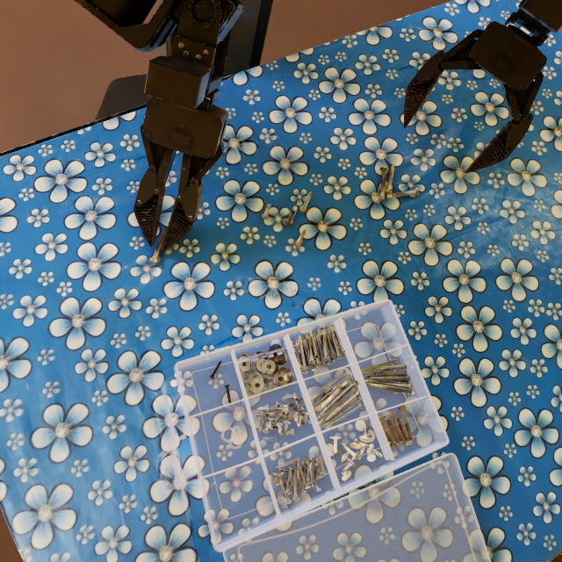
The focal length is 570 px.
As far as I can tell, the spot at pixel (394, 375) is 27 in from the camera.
The distance from the camera to the spot at pixel (421, 138) is 32 in.
The depth of the spot at pixel (372, 272) is 29 in.
Going straight from the spot at pixel (37, 23) to the spot at pixel (281, 25) covers 27 in.
The spot at pixel (37, 23) has a depth from the camera of 63 in.
The spot at pixel (280, 158) is at a depth of 30 in.
Relative to the camera, the spot at pixel (146, 556) sits at a depth of 23 in.
